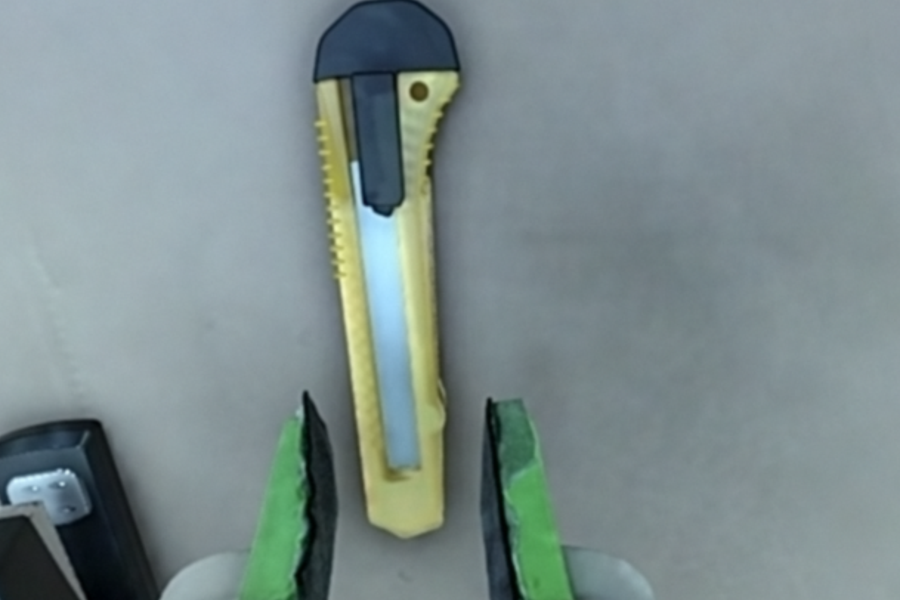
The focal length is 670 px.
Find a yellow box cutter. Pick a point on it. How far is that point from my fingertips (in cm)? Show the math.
Where the fingertips would meet: at (409, 460), depth: about 12.1 cm
Yellow box cutter: at (390, 322), depth: about 18.0 cm
Ahead = object depth - fingertip depth = 18.0 - 12.1 = 5.9 cm
Right of the fingertips: about -0.5 cm
Down from the fingertips: about -1.9 cm
Distance = sqrt(ahead^2 + right^2 + down^2) = sqrt(5.9^2 + (-0.5)^2 + (-1.9)^2) = 6.2 cm
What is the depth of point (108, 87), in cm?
17.4
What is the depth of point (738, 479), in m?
0.20
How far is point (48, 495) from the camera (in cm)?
19.0
